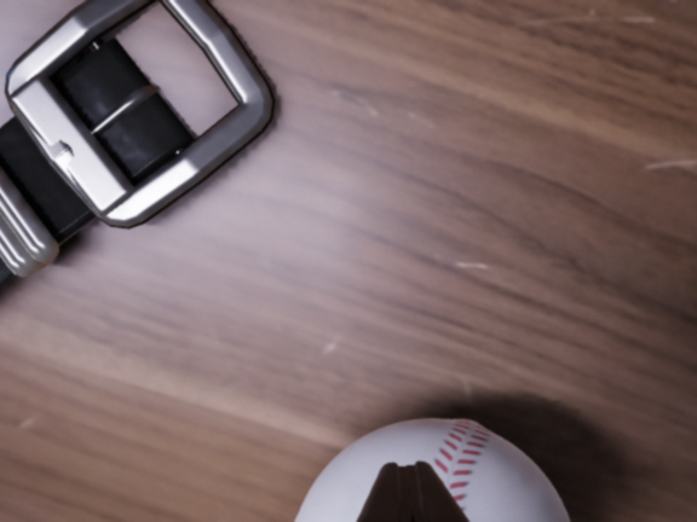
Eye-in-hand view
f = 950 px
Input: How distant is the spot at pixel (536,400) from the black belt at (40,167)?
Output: Approx. 14.8 centimeters.
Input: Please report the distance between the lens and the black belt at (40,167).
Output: Approx. 25.1 centimeters.
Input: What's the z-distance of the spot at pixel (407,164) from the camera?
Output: Approx. 25.3 centimeters.
